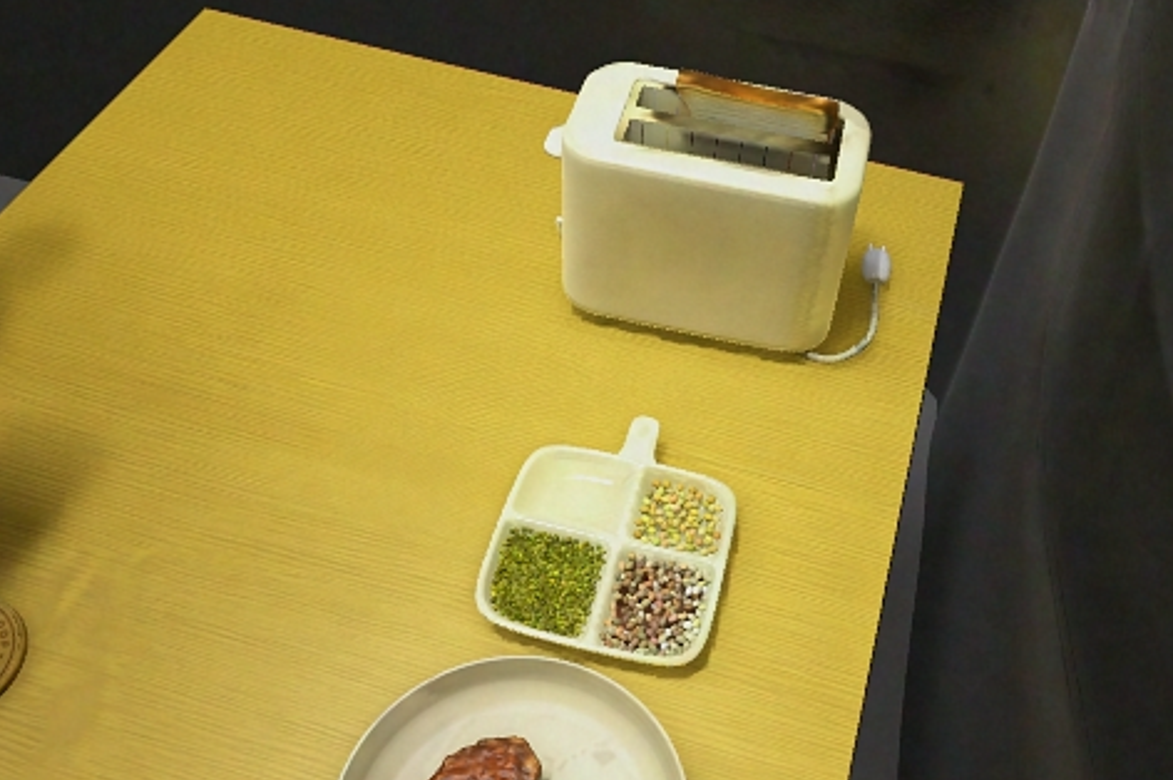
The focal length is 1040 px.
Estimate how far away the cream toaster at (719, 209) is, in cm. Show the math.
Physical size ≈ 22.0 cm
Opposite edges: (561, 178), (852, 235)
Apparent size = √((852 - 561)² + (235 - 178)²) = 297 px
Distance from the camera = focal length · physical size / apparent size = 1040 · 22.0 / 297 = 77.0 cm
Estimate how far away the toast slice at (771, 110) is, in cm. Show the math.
Physical size ≈ 11.9 cm
Opposite edges: (678, 91), (837, 124)
Apparent size = √((837 - 678)² + (124 - 91)²) = 162 px
Distance from the camera = focal length · physical size / apparent size = 1040 · 11.9 / 162 = 76.4 cm
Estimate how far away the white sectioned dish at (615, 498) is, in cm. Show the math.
Physical size ≈ 16.4 cm
Opposite edges: (504, 505), (725, 560)
Apparent size = √((725 - 504)² + (560 - 505)²) = 228 px
Distance from the camera = focal length · physical size / apparent size = 1040 · 16.4 / 228 = 74.8 cm
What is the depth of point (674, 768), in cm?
64.7
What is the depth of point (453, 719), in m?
0.678
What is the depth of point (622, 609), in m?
0.718
